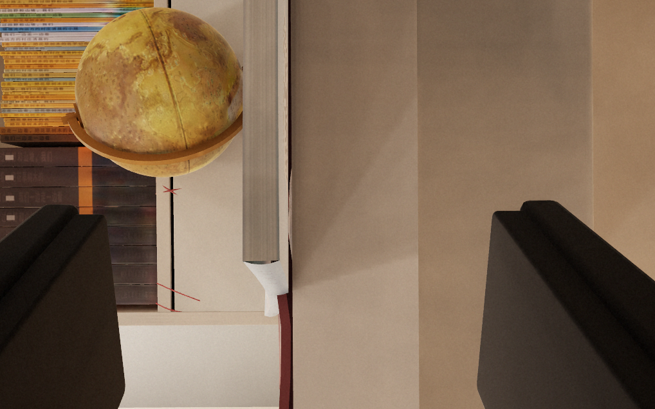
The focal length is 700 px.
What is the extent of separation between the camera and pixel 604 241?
6.4 cm

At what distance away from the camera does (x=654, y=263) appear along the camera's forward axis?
991mm

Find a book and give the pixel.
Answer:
[273, 83]

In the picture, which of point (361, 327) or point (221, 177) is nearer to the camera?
point (361, 327)

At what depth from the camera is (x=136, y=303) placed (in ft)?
3.18

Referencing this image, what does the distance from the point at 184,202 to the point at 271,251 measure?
35.08 inches

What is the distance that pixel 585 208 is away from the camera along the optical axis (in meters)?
0.21

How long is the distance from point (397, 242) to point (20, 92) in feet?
3.11

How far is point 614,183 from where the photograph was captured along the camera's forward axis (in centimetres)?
98.8

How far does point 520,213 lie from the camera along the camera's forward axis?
2.87 inches

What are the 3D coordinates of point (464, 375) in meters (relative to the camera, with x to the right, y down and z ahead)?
(0.041, 0.051, 0.209)

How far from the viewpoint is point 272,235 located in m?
0.09

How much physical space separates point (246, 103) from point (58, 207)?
1.34 inches

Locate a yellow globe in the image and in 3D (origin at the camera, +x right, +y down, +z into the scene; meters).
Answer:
(152, 94), at (-0.192, -0.121, 0.758)

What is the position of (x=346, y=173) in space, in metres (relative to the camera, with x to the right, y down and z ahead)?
(0.004, -0.007, 0.155)

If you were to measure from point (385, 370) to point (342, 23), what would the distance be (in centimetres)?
7.8

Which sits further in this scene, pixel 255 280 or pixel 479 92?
pixel 255 280

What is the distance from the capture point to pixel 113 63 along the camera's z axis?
76.2cm

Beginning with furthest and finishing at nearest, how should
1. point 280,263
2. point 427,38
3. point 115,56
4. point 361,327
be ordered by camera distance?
1. point 115,56
2. point 427,38
3. point 361,327
4. point 280,263
